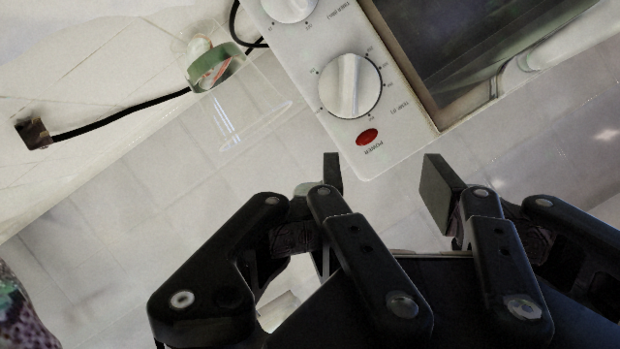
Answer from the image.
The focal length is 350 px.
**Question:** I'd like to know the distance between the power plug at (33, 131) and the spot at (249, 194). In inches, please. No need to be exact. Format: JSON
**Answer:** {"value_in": 12}

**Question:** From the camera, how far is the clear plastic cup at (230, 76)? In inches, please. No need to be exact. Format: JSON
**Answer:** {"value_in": 13}

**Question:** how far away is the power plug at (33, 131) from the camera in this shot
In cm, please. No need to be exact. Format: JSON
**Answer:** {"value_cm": 30}

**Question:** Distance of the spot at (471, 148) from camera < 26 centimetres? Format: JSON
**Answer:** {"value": false}

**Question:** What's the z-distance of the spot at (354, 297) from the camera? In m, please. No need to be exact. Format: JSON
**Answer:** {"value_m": 0.08}

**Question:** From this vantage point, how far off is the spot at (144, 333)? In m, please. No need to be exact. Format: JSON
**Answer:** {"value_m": 0.59}

